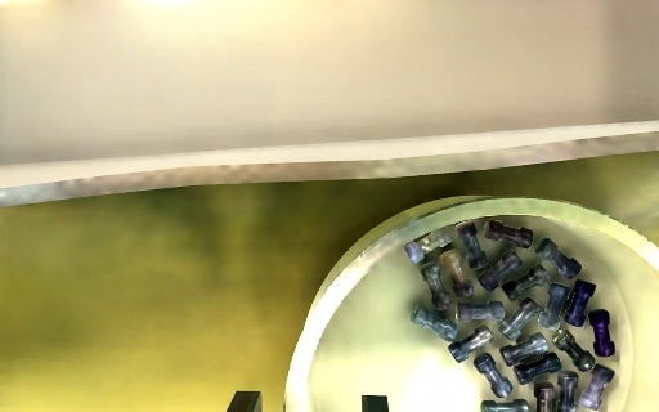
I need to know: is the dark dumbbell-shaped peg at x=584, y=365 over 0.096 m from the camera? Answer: yes
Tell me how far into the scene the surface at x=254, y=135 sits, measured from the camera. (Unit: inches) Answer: Roughly 7.4 in from the viewpoint.
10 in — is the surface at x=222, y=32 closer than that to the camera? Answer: yes
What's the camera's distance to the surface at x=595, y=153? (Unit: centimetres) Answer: Its depth is about 12.6 cm.
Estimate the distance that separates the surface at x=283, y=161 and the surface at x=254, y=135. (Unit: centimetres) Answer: About 6.4 cm apart.
